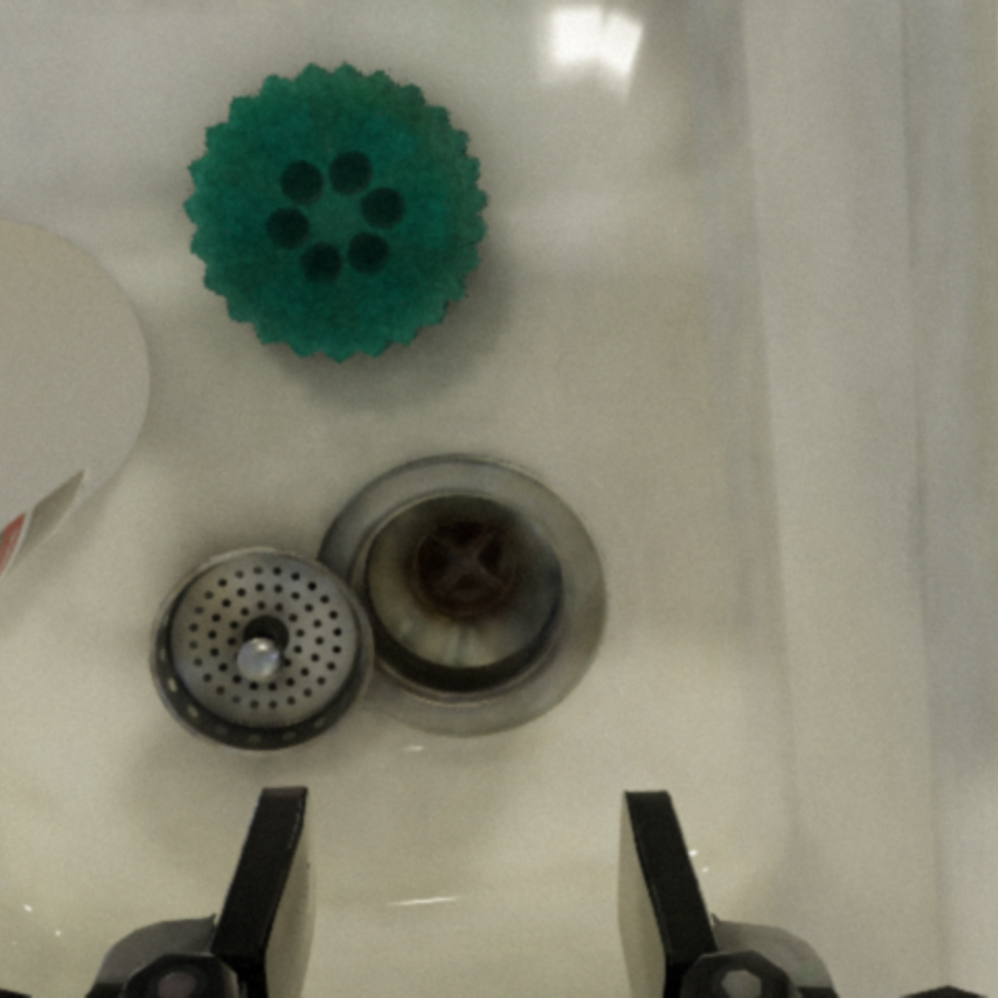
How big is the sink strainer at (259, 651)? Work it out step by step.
Real span ≈ 8.2 cm
Edges: (147, 651), (374, 651)
Span in pixels = 374 − 147 = 227 px
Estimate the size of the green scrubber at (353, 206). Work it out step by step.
Real span ≈ 9.8 cm
Edges: (195, 253), (479, 170)
Span in pixels = √((479 − 195)² + (253 − 170)²) = 296 px
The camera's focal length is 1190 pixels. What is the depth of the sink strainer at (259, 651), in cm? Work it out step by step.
Depth = focal length × real span ÷ span in pixels = 1190 × 8.2 ÷ 227 = 43.0 cm
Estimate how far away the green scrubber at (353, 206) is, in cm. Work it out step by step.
Depth = focal length × real span ÷ span in pixels = 1190 × 9.8 ÷ 296 = 39.4 cm
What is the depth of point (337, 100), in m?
0.379
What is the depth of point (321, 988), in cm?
46.0
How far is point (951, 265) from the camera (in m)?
0.265
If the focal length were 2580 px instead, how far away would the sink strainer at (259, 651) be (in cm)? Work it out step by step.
Depth = focal length × real span ÷ span in pixels = 2580 × 8.2 ÷ 227 = 93.2 cm
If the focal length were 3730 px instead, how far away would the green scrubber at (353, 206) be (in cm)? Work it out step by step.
Depth = focal length × real span ÷ span in pixels = 3730 × 9.8 ÷ 296 = 123.5 cm
